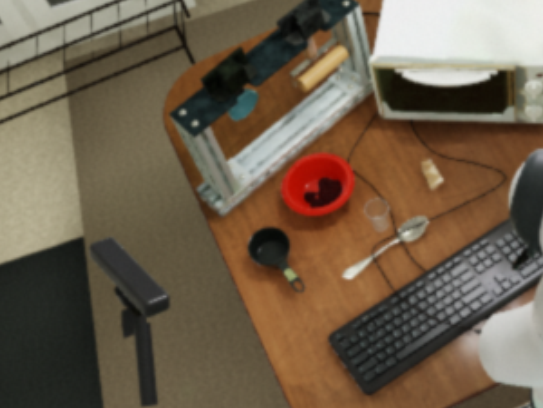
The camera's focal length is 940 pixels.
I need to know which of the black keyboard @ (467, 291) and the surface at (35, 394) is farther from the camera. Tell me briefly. It would be the surface at (35, 394).
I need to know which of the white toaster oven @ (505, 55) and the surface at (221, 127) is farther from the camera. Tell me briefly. It would be the surface at (221, 127).
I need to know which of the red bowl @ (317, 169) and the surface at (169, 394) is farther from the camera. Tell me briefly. It would be the surface at (169, 394).
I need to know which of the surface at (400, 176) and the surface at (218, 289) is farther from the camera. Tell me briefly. It would be the surface at (218, 289).
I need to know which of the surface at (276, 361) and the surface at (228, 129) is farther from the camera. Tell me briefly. It would be the surface at (228, 129).
